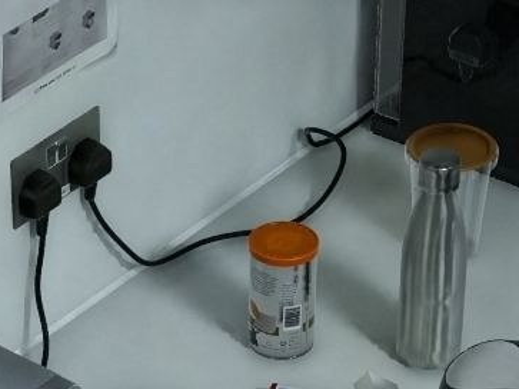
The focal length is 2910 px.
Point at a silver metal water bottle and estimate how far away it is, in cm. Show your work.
Location: (425, 306)
Endpoints: (400, 278), (466, 281)
Size in pixels = √((466 − 400)² + (281 − 278)²) = 66 px
Real size ≈ 6.9 cm
Distance = focal length × real size / size in pixels = 2910 × 6.9 / 66 = 304.2 cm
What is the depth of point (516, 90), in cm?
335.4
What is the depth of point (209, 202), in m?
3.386
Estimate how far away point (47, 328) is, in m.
3.224
